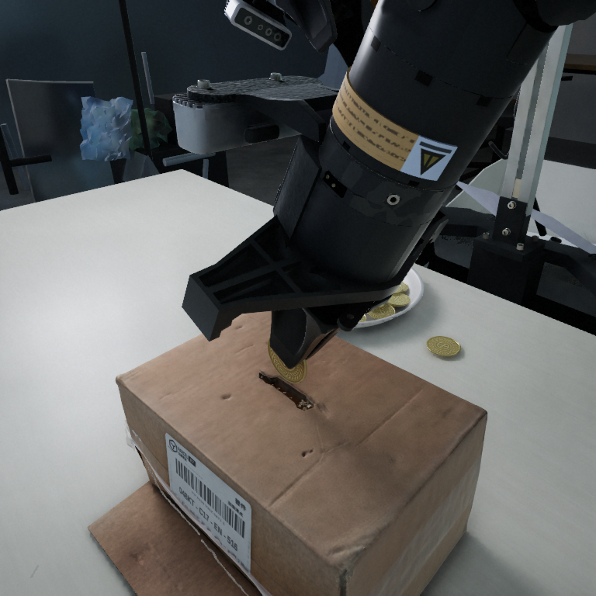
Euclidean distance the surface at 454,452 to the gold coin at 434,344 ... 0.263 m
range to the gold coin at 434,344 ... 0.518 m
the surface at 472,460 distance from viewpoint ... 0.294 m
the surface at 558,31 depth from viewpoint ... 0.537 m
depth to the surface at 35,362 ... 0.512 m
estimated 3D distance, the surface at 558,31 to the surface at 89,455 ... 0.636 m
